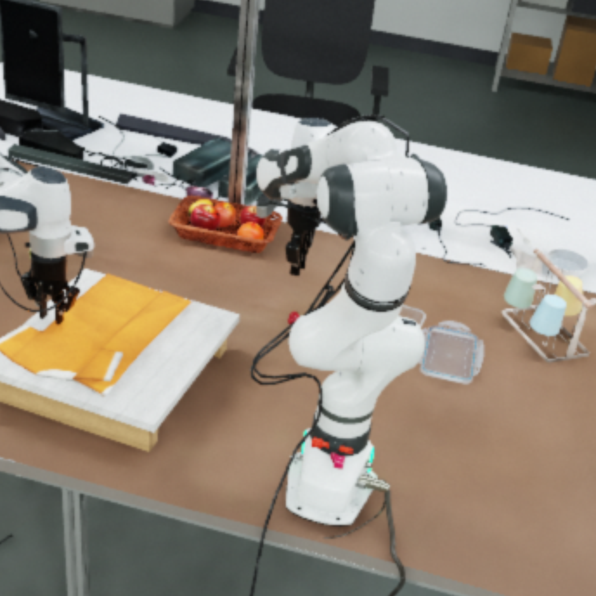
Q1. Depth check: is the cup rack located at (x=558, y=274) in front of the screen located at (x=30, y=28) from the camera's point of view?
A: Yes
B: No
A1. A

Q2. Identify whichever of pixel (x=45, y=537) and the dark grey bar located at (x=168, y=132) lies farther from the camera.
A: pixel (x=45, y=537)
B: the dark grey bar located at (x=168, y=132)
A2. B

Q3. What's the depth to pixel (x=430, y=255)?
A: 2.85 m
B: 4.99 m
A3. A

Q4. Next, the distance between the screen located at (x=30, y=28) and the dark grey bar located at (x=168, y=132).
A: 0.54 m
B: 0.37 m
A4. A

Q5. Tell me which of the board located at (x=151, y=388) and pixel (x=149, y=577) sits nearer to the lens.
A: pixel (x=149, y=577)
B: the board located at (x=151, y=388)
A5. B

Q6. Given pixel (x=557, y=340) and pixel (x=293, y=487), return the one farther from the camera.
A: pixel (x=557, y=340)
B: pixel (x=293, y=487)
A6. A

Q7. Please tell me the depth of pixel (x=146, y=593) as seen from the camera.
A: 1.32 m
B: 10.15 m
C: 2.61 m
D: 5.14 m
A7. C

